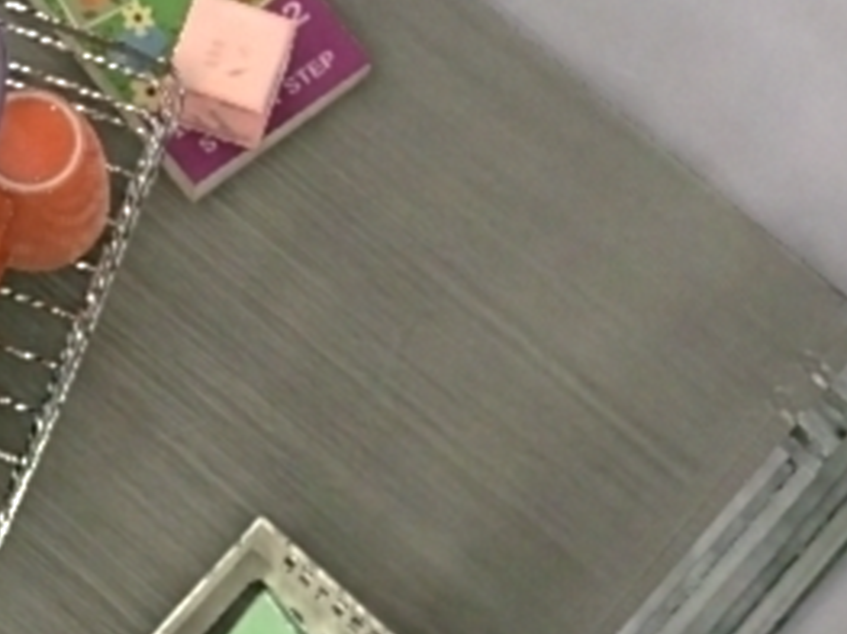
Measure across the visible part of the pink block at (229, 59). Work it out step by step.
True span ≈ 7.5 cm
Opposite edges: (206, 131), (247, 6)
Apparent span = √((247 - 206)² + (131 - 6)²) = 132 px
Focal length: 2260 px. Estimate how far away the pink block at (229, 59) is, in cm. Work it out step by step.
Depth = focal length × true span / apparent span = 2260 × 7.5 / 132 = 128.4 cm
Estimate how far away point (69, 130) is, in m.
1.192
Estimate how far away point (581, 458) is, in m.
1.290
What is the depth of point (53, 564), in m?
1.268
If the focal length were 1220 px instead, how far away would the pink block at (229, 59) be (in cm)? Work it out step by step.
Depth = focal length × true span / apparent span = 1220 × 7.5 / 132 = 69.3 cm
